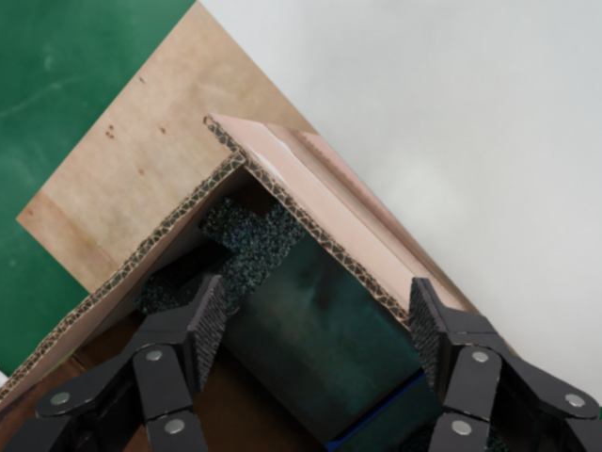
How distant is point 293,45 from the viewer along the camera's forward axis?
38.6 cm

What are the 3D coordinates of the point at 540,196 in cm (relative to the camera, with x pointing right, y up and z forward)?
(20.4, 2.5, 37.6)

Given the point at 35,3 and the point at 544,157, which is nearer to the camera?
the point at 544,157

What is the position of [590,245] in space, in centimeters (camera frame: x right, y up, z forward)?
(24.7, -1.6, 37.6)

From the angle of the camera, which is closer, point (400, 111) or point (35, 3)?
point (400, 111)

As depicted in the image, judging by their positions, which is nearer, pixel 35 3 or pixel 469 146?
pixel 469 146

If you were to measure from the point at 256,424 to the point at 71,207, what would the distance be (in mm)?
775

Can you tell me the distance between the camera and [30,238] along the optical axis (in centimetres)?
127.8

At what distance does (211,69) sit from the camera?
94.9cm

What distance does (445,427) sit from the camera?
0.090 m

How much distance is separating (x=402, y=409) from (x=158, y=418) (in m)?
0.406

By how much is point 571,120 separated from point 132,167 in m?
0.888

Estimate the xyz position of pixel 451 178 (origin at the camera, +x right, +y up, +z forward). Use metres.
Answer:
(0.130, 0.041, 0.384)

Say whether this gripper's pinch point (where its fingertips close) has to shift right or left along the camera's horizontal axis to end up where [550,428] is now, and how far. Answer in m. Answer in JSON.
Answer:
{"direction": "right", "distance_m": 0.050}

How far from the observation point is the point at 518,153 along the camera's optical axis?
37.2 cm

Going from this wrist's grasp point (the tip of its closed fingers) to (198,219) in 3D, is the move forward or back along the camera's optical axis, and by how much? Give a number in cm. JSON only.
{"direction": "forward", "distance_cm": 20.8}

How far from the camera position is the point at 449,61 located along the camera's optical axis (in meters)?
0.369

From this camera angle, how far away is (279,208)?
1.199 feet

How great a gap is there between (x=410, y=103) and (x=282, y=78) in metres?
0.113

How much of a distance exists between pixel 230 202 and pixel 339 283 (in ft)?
0.453

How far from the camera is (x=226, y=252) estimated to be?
53.5 cm

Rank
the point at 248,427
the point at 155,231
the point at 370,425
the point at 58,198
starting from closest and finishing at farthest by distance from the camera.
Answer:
the point at 155,231 → the point at 370,425 → the point at 248,427 → the point at 58,198

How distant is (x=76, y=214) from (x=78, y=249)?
0.273 ft

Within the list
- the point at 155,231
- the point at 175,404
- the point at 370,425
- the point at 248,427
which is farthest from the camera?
the point at 248,427

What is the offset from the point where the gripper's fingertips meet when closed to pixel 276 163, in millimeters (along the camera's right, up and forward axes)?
(-19, 57, 65)

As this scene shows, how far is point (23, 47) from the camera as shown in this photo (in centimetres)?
118.3

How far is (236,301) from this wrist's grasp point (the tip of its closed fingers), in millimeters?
229
